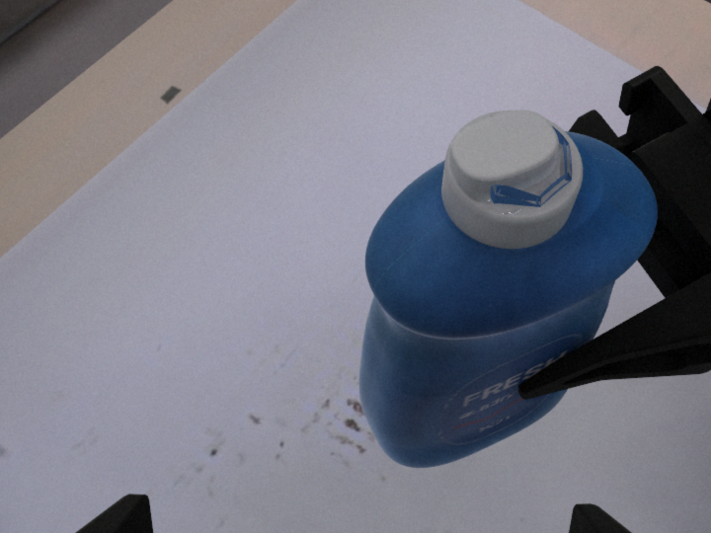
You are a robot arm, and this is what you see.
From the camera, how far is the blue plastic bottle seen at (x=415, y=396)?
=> approximately 9.9 in
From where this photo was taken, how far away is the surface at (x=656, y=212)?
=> approximately 8.6 in
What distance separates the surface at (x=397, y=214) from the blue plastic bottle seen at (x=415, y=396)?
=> approximately 2.9 in
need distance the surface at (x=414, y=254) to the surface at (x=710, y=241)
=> approximately 4.4 in
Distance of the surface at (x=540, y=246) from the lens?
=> approximately 7.5 in
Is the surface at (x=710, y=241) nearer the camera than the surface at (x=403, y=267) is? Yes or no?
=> no
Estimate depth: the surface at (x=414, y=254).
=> approximately 7.9 in
